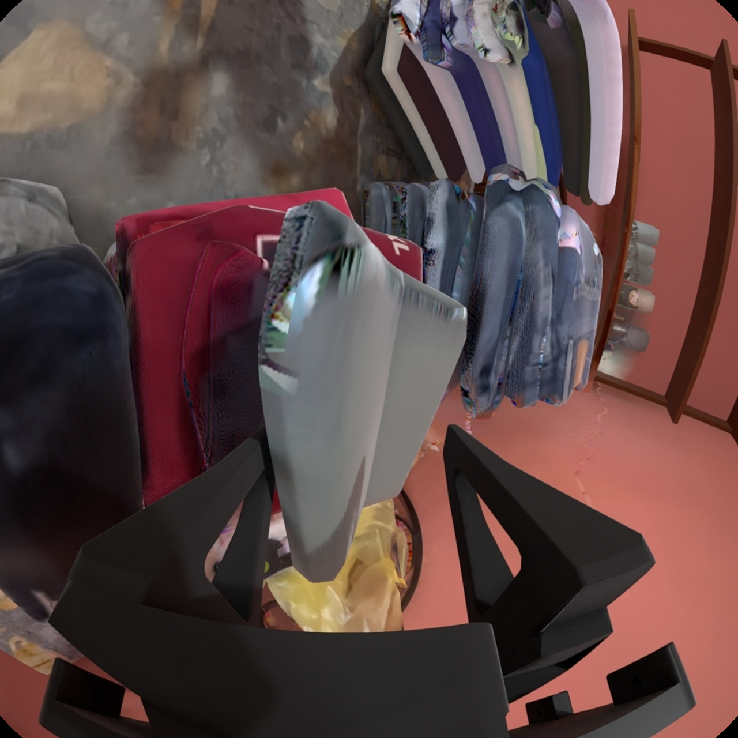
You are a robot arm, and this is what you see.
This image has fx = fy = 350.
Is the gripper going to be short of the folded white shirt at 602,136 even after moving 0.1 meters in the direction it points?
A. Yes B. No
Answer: A. Yes
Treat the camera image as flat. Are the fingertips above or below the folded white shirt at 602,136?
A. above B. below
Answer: B. below
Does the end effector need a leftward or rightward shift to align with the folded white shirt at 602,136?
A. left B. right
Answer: B. right
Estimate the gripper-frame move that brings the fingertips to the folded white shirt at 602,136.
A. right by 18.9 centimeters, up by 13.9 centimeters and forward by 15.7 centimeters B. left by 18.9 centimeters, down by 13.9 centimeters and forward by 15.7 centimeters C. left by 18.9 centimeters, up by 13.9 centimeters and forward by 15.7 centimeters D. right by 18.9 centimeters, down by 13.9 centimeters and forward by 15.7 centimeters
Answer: A. right by 18.9 centimeters, up by 13.9 centimeters and forward by 15.7 centimeters
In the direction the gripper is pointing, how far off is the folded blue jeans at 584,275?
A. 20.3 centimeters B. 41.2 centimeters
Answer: A. 20.3 centimeters
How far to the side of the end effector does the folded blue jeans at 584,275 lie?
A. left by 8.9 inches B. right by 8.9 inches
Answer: B. right by 8.9 inches
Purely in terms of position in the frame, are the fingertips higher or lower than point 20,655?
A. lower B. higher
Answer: B. higher
